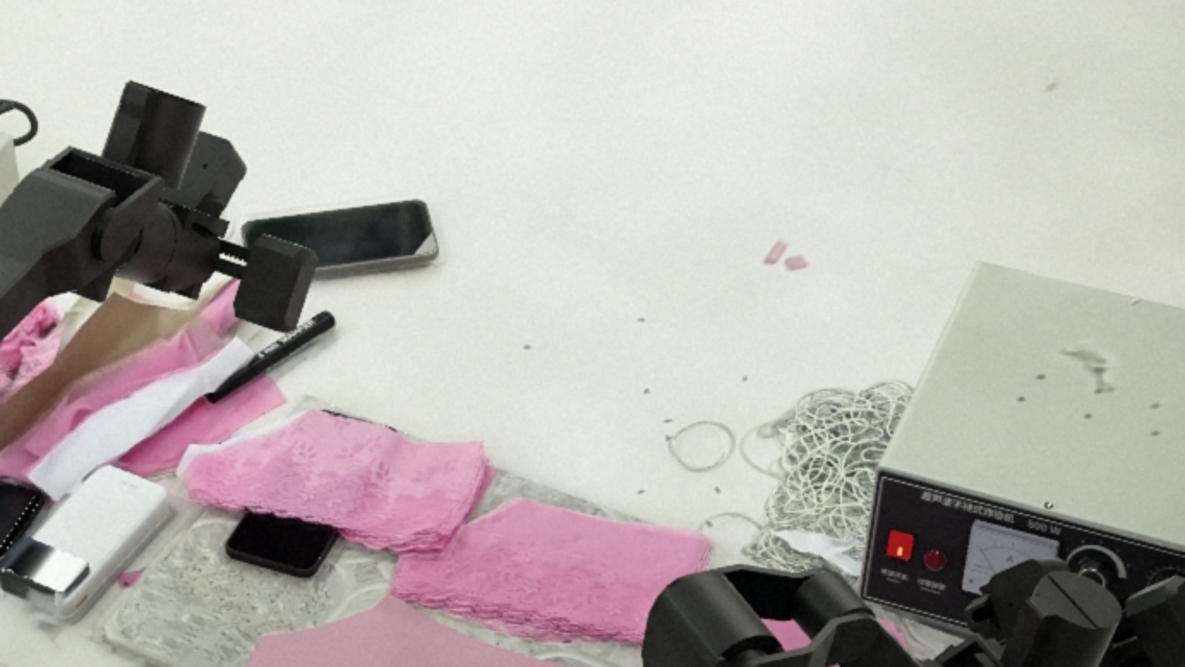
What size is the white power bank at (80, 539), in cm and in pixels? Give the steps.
Physical size ~ 13.9 cm
Endpoints: (23, 600), (140, 478)
Apparent size = sqrt((140 - 23)**2 + (600 - 478)**2) = 169 px
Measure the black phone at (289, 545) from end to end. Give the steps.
Physical size ~ 7.9 cm
Endpoints: (233, 530), (327, 556)
Apparent size = sqrt((327 - 233)**2 + (556 - 530)**2) = 98 px
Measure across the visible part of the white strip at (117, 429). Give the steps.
Physical size ~ 21.3 cm
Endpoints: (35, 485), (244, 343)
Apparent size = sqrt((244 - 35)**2 + (485 - 343)**2) = 253 px
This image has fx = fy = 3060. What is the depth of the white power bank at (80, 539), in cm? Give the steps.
Distance from the camera = focal length * physical size / apparent size = 3060 * 13.9 / 169 = 251.7 cm
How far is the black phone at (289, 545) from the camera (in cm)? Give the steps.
Distance from the camera = focal length * physical size / apparent size = 3060 * 7.9 / 98 = 246.7 cm
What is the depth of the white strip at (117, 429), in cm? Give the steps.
Distance from the camera = focal length * physical size / apparent size = 3060 * 21.3 / 253 = 257.6 cm
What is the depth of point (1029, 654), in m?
1.97
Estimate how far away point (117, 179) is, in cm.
202.9
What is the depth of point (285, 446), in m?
2.44
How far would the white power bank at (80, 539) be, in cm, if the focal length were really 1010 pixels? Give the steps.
Distance from the camera = focal length * physical size / apparent size = 1010 * 13.9 / 169 = 83.1 cm
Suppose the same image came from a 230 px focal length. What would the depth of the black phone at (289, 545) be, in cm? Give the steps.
Distance from the camera = focal length * physical size / apparent size = 230 * 7.9 / 98 = 18.5 cm
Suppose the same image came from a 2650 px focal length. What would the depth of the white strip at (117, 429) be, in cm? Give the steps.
Distance from the camera = focal length * physical size / apparent size = 2650 * 21.3 / 253 = 223.1 cm
